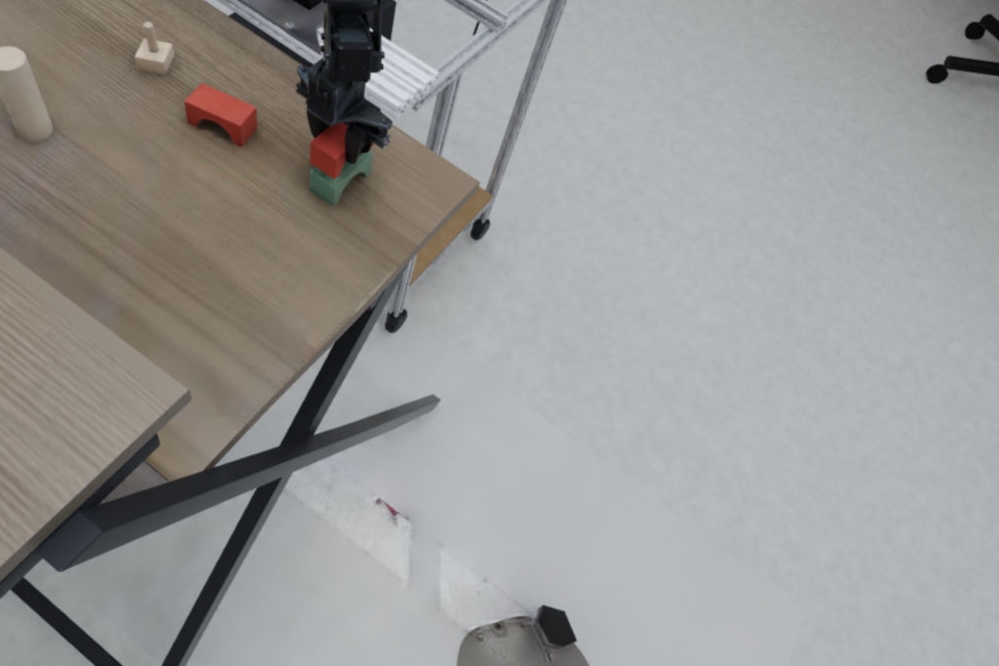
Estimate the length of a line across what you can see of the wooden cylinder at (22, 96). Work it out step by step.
Real size ≈ 9.3 cm
Opposite edges: (0, 46), (41, 139)
Size in the image = √((41 - 0)² + (139 - 46)²) = 102 px
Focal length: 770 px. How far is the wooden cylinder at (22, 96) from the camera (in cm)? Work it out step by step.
Distance from the camera = focal length × real size / size in the image = 770 × 9.3 / 102 = 70.2 cm
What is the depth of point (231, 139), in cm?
76.5
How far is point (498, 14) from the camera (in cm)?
98.2
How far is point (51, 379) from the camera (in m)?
0.464
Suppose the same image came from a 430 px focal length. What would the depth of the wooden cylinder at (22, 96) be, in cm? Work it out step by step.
Distance from the camera = focal length × real size / size in the image = 430 × 9.3 / 102 = 39.2 cm
